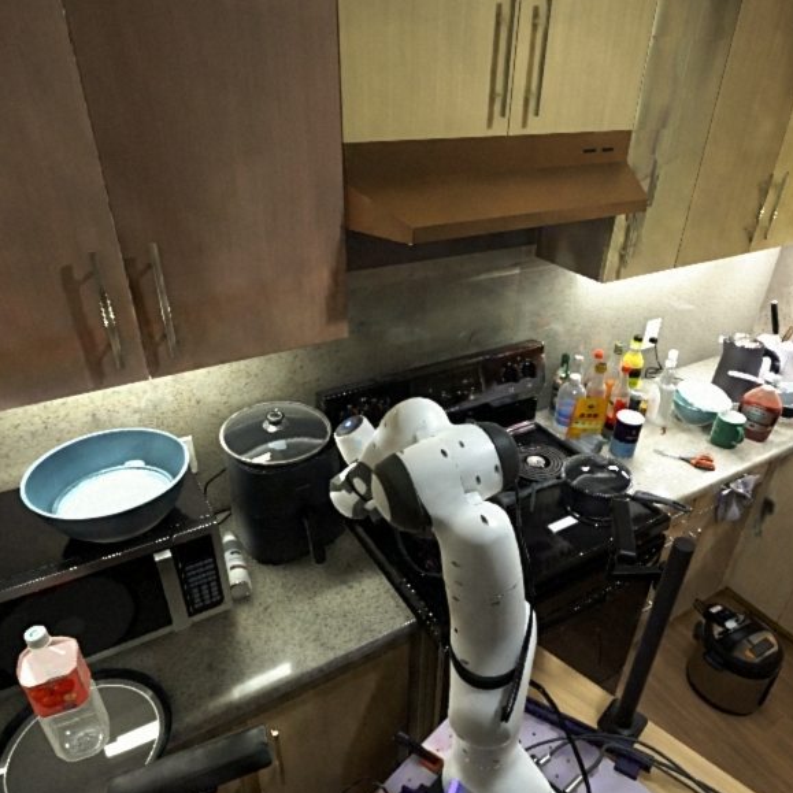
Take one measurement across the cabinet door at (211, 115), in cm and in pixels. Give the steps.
True size ≈ 40.7 cm
Edges: (94, 140), (339, 89)
Size in pixels = √((339 − 94)² + (140 − 89)²) = 250 px
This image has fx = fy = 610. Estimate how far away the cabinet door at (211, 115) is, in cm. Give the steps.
Depth = focal length × true size ÷ size in pixels = 610 × 40.7 ÷ 250 = 99.3 cm
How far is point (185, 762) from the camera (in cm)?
68.7
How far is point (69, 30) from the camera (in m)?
0.84
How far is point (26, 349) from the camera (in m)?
0.99
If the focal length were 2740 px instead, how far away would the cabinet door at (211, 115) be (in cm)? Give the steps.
Depth = focal length × true size ÷ size in pixels = 2740 × 40.7 ÷ 250 = 446.1 cm
